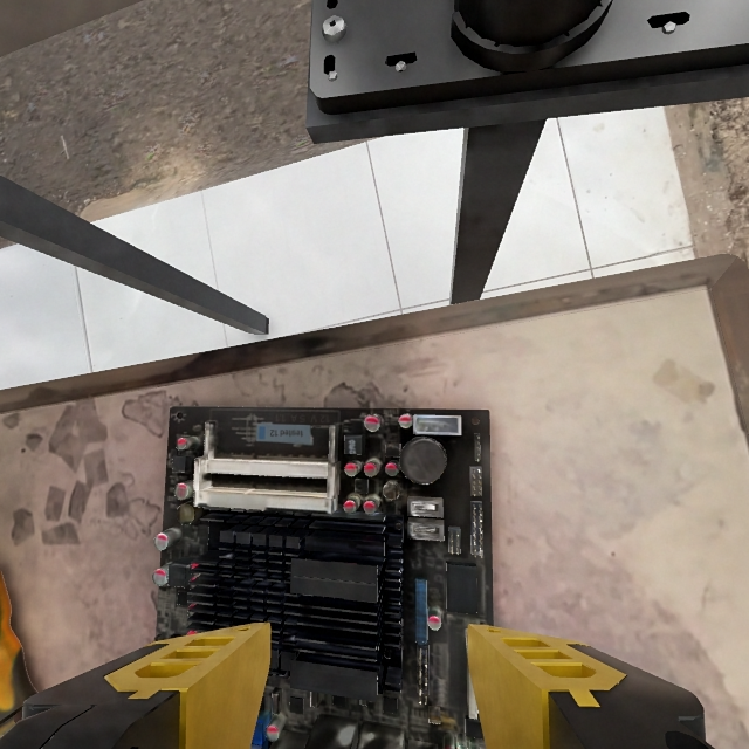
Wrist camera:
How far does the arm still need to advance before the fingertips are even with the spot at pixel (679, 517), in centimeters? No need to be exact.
3
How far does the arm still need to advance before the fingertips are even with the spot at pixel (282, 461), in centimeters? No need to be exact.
6
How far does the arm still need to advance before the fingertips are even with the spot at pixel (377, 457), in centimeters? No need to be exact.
5
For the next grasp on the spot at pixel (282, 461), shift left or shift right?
left
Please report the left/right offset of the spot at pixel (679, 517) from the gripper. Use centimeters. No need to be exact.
right 13
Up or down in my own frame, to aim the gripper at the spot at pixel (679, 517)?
up
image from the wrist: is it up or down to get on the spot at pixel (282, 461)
up
